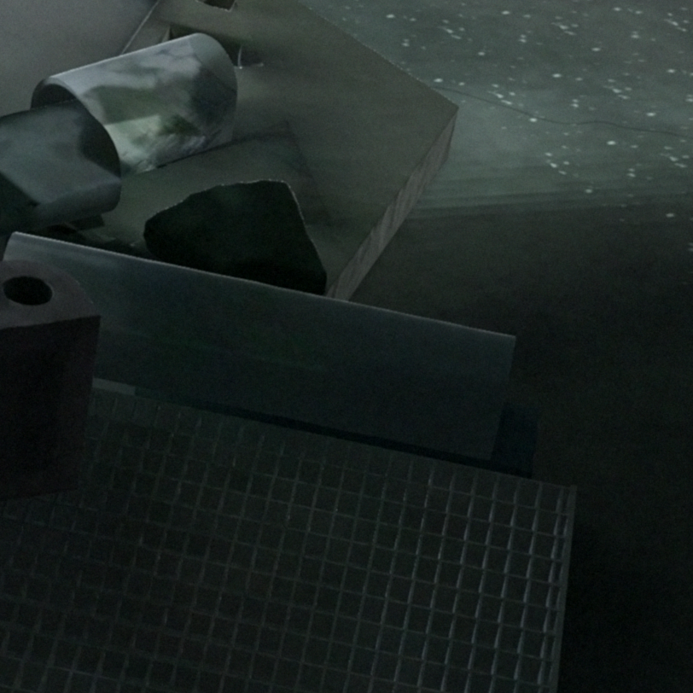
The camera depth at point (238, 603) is 3.84 m.
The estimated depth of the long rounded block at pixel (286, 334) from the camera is 4.13 m.
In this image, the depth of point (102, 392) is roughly 4.18 m.
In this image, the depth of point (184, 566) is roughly 3.89 m.
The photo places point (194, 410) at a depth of 4.17 m.
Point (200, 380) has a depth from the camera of 4.16 m.
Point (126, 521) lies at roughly 3.93 m from the camera.
